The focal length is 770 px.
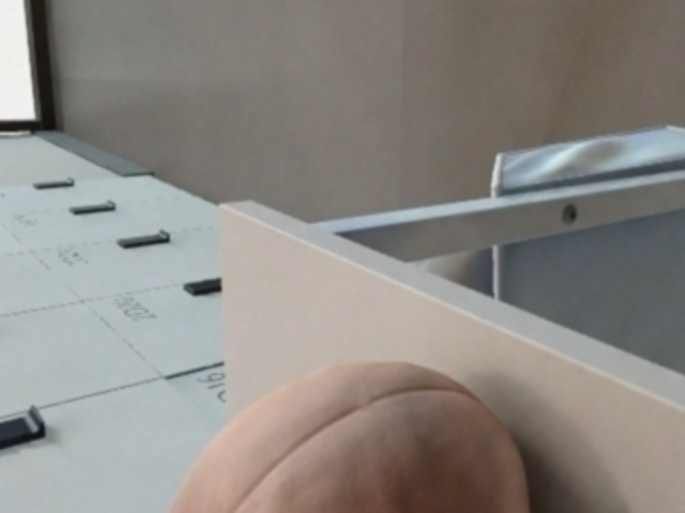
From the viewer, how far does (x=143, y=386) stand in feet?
3.59

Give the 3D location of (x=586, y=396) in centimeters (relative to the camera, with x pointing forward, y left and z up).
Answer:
(16.4, -5.4, -3.1)

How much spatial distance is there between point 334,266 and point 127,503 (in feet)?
2.19

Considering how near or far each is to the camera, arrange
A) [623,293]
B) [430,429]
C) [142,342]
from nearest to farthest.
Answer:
1. [430,429]
2. [623,293]
3. [142,342]

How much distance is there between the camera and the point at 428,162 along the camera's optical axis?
1.40m

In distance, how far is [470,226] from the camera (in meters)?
0.35

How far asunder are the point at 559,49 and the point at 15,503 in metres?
0.89

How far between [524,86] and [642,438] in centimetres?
108.5

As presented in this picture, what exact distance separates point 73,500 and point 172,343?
0.41m

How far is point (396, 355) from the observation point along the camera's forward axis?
0.737ft

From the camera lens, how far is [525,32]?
45.25 inches

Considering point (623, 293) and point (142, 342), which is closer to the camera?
point (623, 293)

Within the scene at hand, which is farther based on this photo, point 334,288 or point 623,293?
point 623,293

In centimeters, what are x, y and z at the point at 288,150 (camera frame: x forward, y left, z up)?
(184.2, 12.1, 25.2)

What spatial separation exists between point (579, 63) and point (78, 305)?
37.00 inches

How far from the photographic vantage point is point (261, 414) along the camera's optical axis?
16.8 cm

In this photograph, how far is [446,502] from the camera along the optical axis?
0.15 meters

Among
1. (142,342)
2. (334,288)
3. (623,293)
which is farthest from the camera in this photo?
(142,342)

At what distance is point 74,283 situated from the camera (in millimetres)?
1529

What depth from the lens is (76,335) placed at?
1.27 metres

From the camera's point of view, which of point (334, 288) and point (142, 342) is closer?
point (334, 288)

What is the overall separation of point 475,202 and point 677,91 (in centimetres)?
71.0

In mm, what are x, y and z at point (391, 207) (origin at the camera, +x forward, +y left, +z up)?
(1523, -101, 97)
